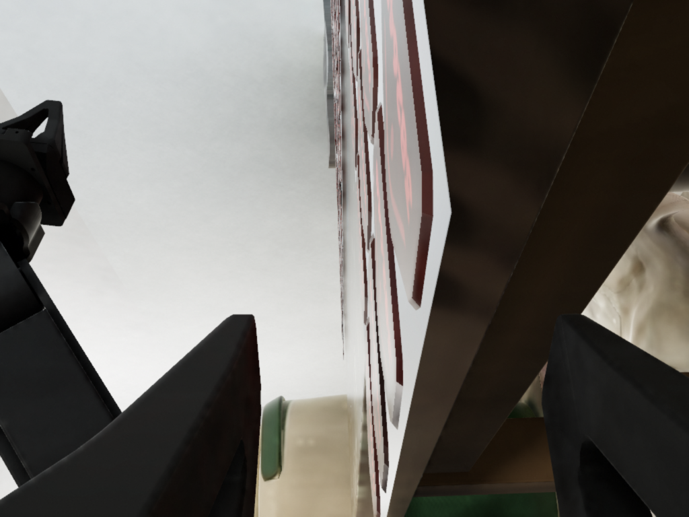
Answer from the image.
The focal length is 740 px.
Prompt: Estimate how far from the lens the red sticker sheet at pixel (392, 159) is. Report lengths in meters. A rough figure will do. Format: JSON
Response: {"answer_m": 0.07}

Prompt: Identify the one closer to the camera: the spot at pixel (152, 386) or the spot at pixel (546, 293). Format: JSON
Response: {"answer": "spot at pixel (152, 386)"}

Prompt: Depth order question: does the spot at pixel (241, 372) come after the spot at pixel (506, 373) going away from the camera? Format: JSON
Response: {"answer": false}

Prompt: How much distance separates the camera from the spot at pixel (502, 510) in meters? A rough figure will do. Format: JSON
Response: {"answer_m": 0.81}

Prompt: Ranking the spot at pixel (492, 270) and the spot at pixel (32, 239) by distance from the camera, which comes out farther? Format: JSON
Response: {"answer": "spot at pixel (32, 239)"}

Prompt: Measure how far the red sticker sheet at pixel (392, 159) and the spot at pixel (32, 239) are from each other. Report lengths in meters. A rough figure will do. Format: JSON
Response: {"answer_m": 0.59}

